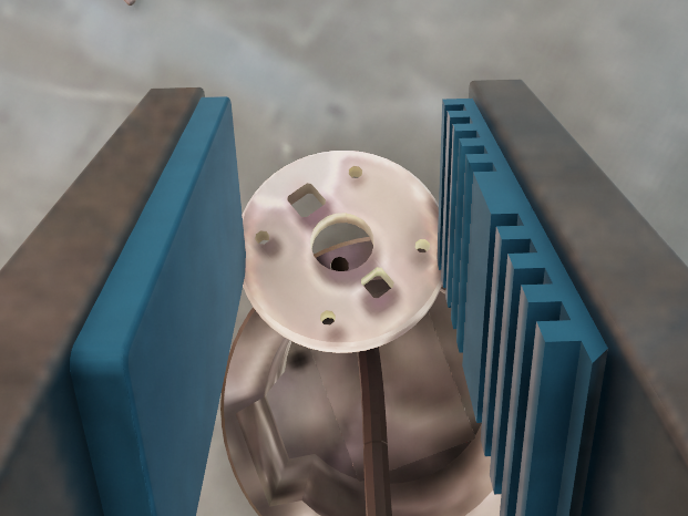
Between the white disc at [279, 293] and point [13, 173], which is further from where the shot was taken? Point [13, 173]
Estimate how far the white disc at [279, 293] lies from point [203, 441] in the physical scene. About 1.1 inches
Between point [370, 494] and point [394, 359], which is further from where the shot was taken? Point [394, 359]
